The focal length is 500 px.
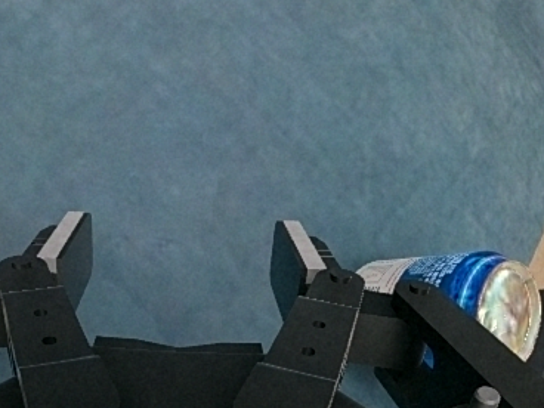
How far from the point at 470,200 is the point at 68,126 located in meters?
0.299

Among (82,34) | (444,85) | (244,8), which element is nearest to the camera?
(82,34)

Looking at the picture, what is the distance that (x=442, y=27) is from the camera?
1.300ft

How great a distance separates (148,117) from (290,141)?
0.090 m

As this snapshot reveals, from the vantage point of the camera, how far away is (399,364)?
11.5 centimetres

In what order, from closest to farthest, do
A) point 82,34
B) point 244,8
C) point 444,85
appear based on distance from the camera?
point 82,34 < point 244,8 < point 444,85

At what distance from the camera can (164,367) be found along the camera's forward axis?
8.0cm

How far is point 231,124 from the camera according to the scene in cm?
29.4

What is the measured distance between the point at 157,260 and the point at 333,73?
17.4 centimetres

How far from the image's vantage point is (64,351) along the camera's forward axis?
0.231ft

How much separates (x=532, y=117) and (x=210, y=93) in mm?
326

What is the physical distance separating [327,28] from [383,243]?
15.3cm

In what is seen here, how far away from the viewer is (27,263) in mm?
102

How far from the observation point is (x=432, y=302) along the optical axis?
10.9cm

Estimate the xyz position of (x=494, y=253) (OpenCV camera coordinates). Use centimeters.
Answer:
(11.3, 2.6, 23.7)

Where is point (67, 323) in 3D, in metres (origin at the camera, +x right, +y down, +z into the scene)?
(-0.034, 0.021, 0.078)

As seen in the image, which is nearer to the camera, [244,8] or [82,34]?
[82,34]

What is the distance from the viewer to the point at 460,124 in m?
0.385

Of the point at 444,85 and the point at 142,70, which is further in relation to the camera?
the point at 444,85

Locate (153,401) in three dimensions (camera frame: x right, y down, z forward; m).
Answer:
(-0.017, 0.031, 0.072)

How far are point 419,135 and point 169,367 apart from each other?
31.8 centimetres

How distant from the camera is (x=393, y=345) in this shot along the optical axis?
113 millimetres
